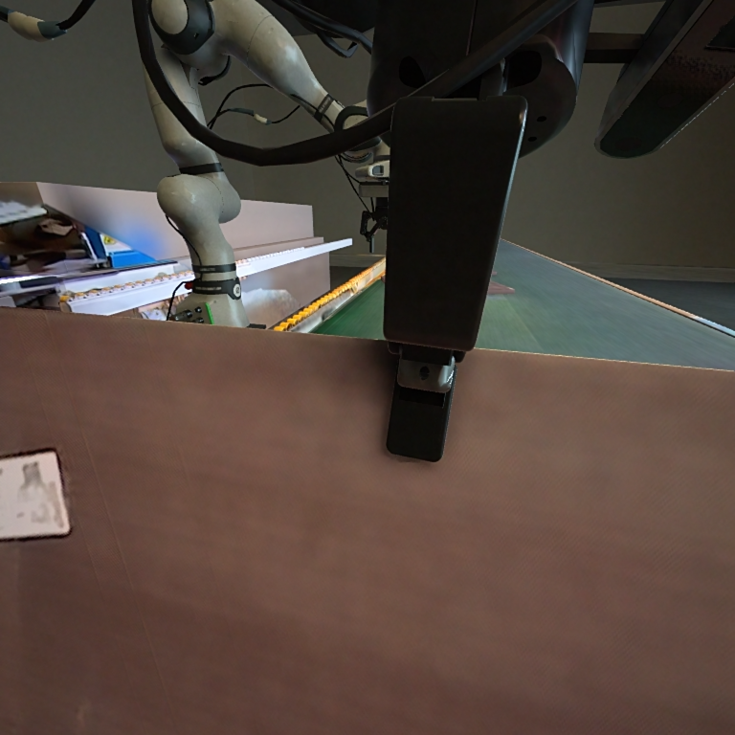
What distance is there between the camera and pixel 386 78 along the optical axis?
0.110m

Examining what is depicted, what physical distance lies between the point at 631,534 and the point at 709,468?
0.033m

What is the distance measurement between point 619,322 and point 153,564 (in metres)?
1.323

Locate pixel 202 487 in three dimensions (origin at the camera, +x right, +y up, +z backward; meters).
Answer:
(-0.075, -0.055, -0.154)

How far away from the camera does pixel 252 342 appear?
0.145m

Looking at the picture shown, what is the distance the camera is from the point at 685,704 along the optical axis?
0.384ft

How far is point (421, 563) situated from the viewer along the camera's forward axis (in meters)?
0.134

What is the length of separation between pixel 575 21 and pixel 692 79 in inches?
2.24

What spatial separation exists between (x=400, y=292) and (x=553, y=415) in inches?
2.98

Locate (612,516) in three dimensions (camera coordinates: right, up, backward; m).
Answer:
(0.087, -0.053, -0.119)

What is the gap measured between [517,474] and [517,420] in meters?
0.020

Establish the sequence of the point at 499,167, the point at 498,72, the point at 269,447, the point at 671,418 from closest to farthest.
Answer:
1. the point at 499,167
2. the point at 498,72
3. the point at 671,418
4. the point at 269,447

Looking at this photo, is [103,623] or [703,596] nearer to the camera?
[703,596]

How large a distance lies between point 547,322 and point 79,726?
3.988 ft

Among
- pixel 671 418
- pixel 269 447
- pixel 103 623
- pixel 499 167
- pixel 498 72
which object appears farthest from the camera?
pixel 103 623

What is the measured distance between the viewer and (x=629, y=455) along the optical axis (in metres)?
0.117

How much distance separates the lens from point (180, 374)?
15.3 cm

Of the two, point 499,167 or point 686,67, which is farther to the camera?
point 686,67

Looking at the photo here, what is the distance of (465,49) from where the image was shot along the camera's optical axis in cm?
9.3

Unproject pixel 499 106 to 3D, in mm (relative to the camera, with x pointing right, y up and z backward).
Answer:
(26, 51, -66)

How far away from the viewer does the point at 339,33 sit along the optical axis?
0.163 metres

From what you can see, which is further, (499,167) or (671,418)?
(671,418)

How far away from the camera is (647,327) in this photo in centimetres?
104.1
